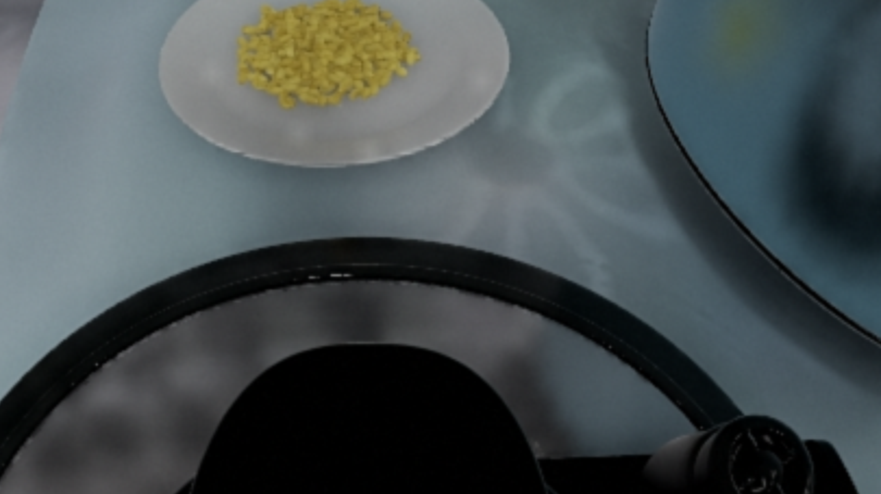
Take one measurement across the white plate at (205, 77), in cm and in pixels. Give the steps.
Real size ≈ 15.0 cm
Edges: (159, 60), (508, 60)
Apparent size = 508 − 159 = 349 px
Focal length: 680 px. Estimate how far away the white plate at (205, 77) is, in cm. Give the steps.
Distance = focal length × real size / apparent size = 680 × 15.0 / 349 = 29.2 cm
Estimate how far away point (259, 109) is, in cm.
26.8
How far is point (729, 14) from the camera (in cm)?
18.3
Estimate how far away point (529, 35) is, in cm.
31.3
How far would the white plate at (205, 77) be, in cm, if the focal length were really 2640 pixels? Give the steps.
Distance = focal length × real size / apparent size = 2640 × 15.0 / 349 = 113.5 cm
